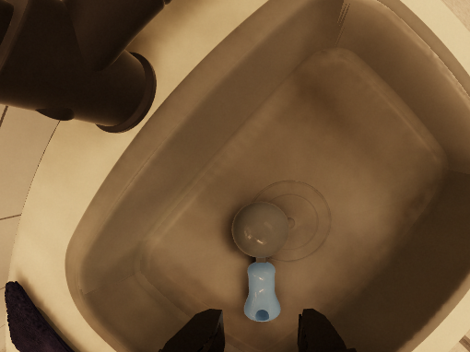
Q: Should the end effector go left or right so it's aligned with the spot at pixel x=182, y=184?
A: Left, no doubt.
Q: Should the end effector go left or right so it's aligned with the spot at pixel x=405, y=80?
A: Right, no doubt.
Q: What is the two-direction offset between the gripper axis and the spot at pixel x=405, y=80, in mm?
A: Go 87 millimetres right and 131 millimetres up.
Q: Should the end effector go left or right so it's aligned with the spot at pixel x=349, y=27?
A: Right, no doubt.
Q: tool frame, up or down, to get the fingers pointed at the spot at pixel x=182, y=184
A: The gripper should go up.
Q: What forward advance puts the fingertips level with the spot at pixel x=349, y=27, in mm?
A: Around 13 millimetres to go.
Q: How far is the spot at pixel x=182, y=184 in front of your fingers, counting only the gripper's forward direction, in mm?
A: Close to 37 millimetres.
